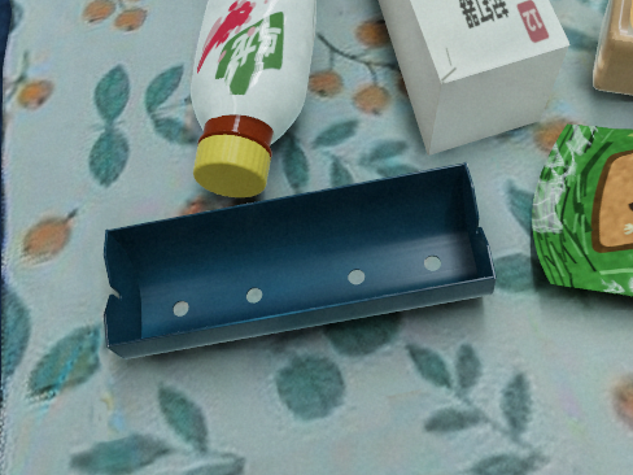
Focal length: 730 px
* **farther object (the white drink bottle located at 258,83 | point 105,160):** Point 105,160.
* **range the white drink bottle located at 258,83 to the dark teal case located at 215,277:** 10 cm.
* **camera-to-dark teal case located at 215,277 distance:** 36 cm.
* **distance between point 472,338 and point 261,306:** 10 cm.
* **3D dist point 394,471 to point 411,70:** 20 cm.
* **measured depth of point 261,306:** 35 cm.
